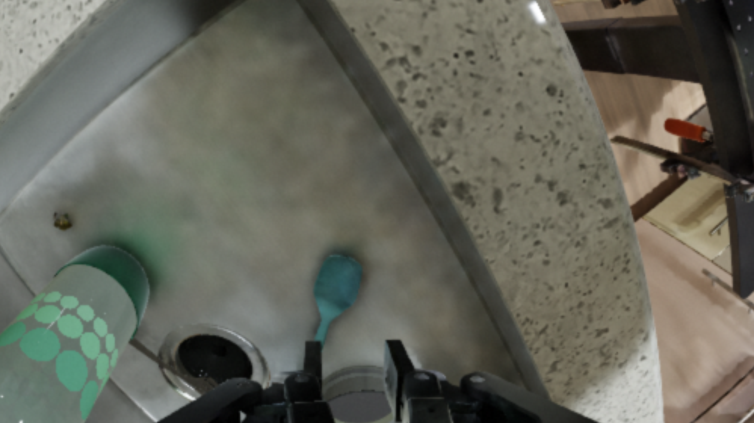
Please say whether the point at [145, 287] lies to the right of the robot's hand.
nope
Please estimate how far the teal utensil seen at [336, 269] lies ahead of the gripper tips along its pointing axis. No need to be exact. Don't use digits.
nineteen centimetres
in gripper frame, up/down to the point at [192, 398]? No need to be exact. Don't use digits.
down by sixteen centimetres
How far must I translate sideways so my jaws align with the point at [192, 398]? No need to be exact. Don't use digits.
left by sixteen centimetres
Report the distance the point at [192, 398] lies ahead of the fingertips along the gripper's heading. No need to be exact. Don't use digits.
twenty-four centimetres
